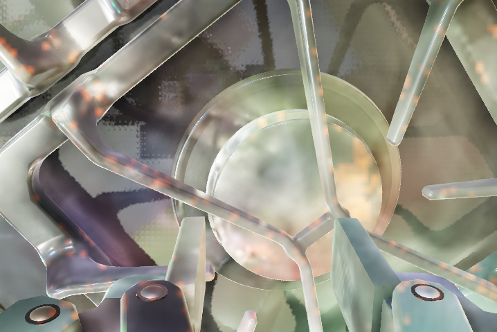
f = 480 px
Input: Is the gripper currently to the right of the stove grate near (x=85, y=23), so that it must move left? Write 1 for yes and 0 for no.
Output: 1
Input: Is the fingertip distance to the spot at pixel (x=149, y=123) shorter than 6cm? Write 1 for yes and 0 for no.
Output: 0
Input: Sideways adjustment for the spot at pixel (x=489, y=161) (centimeters)?
Output: right: 13.4
